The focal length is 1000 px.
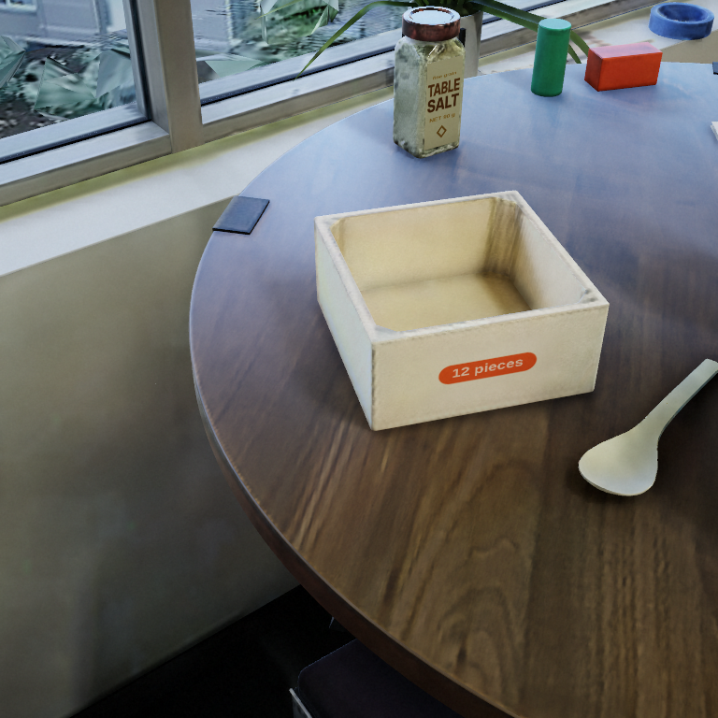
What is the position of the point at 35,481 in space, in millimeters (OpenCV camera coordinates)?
(-390, 147, 1202)

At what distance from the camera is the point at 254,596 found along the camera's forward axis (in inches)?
63.21

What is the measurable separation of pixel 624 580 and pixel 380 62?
107.9cm

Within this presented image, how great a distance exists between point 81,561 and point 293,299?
81.3 centimetres

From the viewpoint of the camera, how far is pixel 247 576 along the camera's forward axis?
1.564 meters

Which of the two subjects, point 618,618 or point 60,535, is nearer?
point 618,618

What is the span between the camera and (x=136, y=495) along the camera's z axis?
131.9 centimetres

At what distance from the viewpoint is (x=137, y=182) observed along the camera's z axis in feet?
3.887

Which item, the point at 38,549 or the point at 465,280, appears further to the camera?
the point at 38,549

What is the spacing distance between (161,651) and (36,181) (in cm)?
75.7

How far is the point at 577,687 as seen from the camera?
0.416 meters

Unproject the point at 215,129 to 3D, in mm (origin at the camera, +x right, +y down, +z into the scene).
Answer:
(-182, -291, 1261)

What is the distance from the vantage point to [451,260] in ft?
2.105

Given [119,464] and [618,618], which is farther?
[119,464]

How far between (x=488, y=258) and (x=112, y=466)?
0.763 m

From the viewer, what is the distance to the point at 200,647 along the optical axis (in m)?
1.578

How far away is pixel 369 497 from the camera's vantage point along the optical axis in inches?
19.76

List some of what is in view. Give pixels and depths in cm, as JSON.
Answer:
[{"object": "wooden box", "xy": [436, 341], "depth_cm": 51.3}, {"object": "red block", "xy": [634, 63], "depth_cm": 89.7}, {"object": "salt jar", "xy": [420, 133], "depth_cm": 78.2}, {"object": "white spoon", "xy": [602, 466], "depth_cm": 51.5}, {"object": "blue tape roll", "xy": [705, 18], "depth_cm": 157.7}, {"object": "green cylinder block", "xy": [551, 69], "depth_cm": 87.9}]
